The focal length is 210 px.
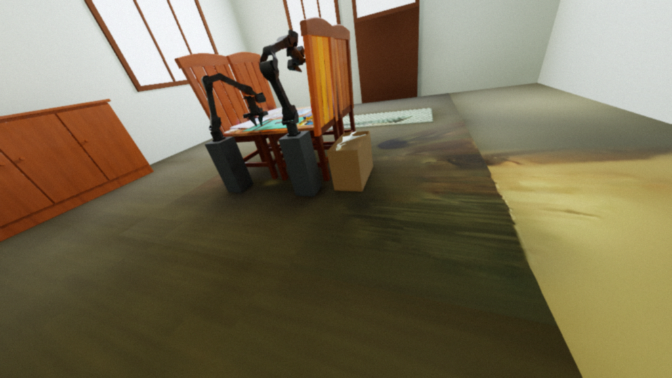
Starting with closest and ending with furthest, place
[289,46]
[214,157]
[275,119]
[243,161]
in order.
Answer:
[289,46] → [214,157] → [243,161] → [275,119]

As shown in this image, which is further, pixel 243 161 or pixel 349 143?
pixel 243 161

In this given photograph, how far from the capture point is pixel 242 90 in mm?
1465

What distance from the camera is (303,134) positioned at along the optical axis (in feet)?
4.10

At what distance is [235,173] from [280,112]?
2.587 ft

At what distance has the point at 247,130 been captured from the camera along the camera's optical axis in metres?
1.60

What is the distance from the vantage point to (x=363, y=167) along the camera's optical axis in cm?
136.0

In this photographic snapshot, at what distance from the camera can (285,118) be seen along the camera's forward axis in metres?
1.22

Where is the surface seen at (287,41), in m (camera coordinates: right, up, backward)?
(-0.261, 0.787, -1.128)

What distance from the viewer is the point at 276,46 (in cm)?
106.2

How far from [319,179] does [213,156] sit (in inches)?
30.60

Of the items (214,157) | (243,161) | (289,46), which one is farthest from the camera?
(243,161)

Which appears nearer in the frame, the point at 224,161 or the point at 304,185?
the point at 304,185

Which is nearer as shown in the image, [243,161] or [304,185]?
[304,185]

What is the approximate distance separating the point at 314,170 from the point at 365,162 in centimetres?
34.7

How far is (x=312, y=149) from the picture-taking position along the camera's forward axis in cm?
134.7

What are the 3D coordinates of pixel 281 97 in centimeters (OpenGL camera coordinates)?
(-29.4, 49.1, -113.3)

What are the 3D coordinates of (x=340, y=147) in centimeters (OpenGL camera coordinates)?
(2.6, 25.3, -128.4)

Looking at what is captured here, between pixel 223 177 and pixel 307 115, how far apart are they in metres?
0.79

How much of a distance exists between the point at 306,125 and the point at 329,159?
12.95 inches

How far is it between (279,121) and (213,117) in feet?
1.51

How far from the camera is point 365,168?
4.572ft

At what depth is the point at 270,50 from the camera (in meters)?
1.02
